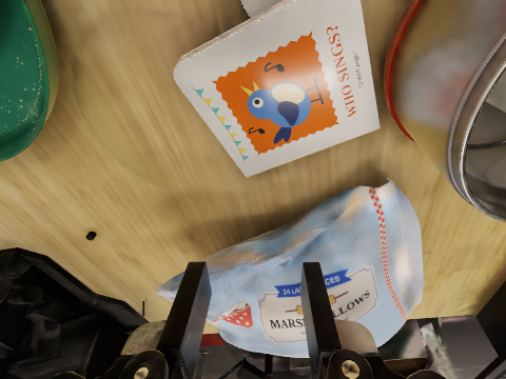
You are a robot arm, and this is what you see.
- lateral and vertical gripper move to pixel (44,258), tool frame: 24 centimetres left and 11 centimetres down
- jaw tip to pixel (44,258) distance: 29 centimetres
